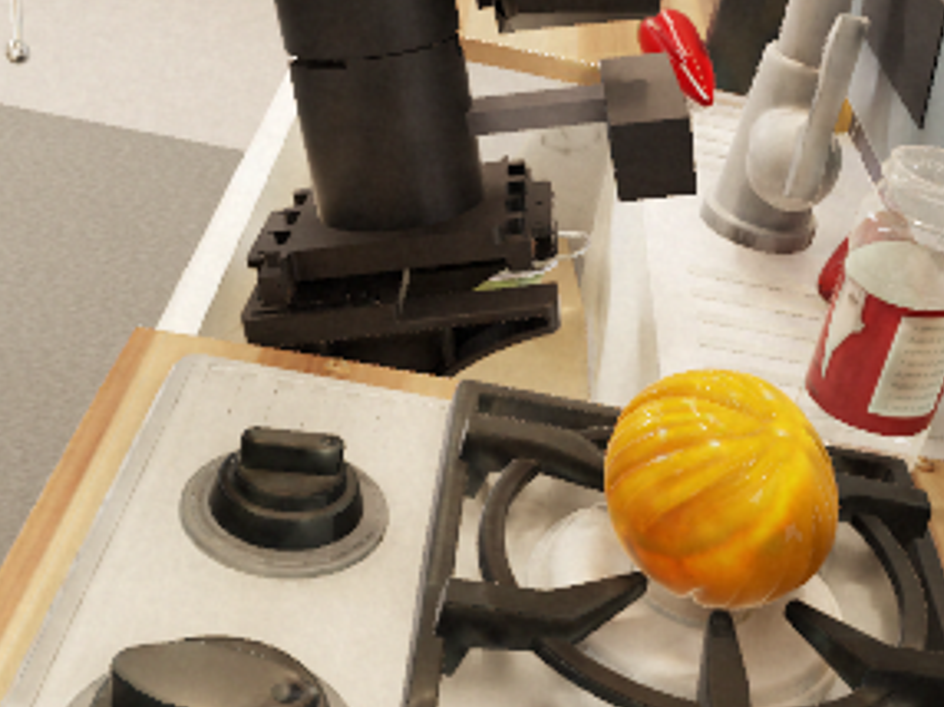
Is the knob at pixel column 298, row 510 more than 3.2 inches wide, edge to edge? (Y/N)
N
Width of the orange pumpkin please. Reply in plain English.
roughly 2.1 inches
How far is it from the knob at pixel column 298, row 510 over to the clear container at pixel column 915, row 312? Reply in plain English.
roughly 7.2 inches
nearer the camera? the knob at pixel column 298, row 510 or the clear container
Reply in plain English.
Pretty sure it's the knob.
